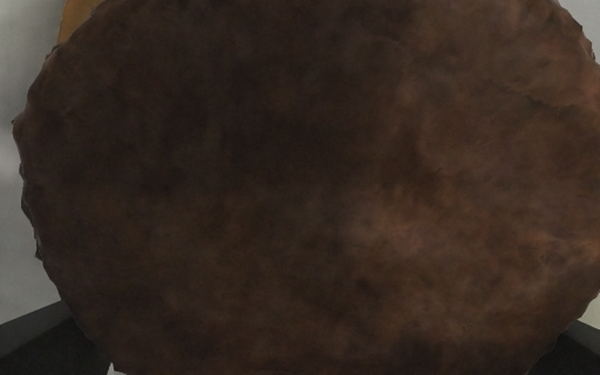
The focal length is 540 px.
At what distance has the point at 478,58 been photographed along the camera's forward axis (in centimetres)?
6.6

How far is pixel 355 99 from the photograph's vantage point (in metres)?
0.07

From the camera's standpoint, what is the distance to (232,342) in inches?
3.50

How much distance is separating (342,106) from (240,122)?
0.01 metres

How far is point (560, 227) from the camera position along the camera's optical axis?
76 millimetres

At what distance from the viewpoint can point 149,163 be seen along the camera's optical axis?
74 millimetres

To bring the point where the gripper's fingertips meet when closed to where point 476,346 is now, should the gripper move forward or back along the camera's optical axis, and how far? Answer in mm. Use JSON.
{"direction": "back", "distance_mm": 23}

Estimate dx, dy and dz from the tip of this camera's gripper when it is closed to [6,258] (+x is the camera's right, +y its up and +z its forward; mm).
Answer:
(-97, 4, 63)

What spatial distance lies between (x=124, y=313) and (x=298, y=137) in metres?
0.04

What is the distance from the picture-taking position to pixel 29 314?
0.292ft

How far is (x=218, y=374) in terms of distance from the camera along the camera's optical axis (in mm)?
93

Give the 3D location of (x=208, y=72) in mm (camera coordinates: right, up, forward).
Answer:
(-12, 15, 69)

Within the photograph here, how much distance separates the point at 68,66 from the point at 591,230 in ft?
0.24

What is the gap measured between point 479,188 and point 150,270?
0.05 metres

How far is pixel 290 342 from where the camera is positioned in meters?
0.09

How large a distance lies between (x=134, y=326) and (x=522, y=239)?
62 mm

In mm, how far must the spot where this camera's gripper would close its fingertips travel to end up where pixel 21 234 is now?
108

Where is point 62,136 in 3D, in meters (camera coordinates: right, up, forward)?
(-0.032, 0.007, 0.073)

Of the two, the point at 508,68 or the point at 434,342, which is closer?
the point at 508,68

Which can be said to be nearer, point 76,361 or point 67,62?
point 67,62

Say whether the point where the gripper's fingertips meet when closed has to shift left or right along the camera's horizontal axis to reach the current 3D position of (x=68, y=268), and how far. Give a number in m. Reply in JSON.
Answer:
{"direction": "left", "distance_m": 0.038}

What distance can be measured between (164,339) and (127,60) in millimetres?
47

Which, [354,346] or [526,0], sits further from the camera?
[354,346]

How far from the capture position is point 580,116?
69 mm

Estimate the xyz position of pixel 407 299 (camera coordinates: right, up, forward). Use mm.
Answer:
(17, -17, 83)
